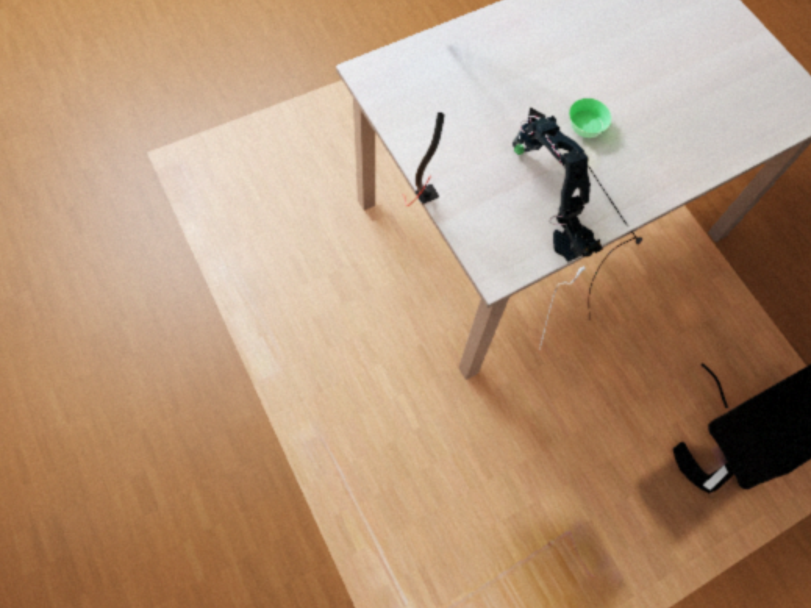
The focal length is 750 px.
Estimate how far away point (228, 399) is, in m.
2.35
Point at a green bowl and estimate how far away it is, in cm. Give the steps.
Position in the image: (591, 125)
Endpoints: (570, 118), (610, 118)
Size in pixels = 610 − 570 = 40 px
Physical size ≈ 10.6 cm
Depth = focal length × physical size ÷ size in pixels = 750 × 10.6 ÷ 40 = 198.8 cm
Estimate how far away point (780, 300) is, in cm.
265.3
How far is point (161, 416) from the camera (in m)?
2.31
